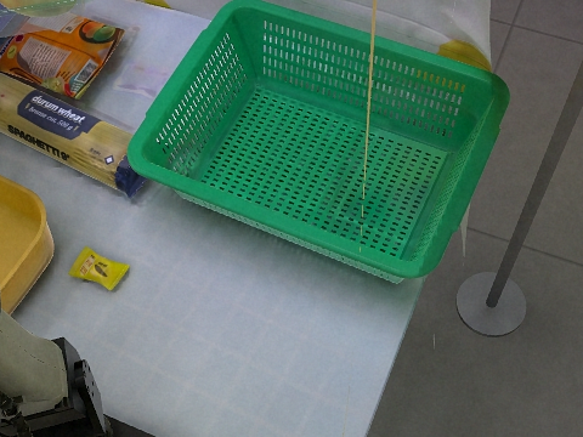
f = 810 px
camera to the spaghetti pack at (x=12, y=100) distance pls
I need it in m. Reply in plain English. I'd say 0.971 meters.
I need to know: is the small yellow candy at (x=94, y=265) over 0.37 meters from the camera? Yes
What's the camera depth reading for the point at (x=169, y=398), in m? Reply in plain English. The camera is 0.822 meters from the point at (x=169, y=398).
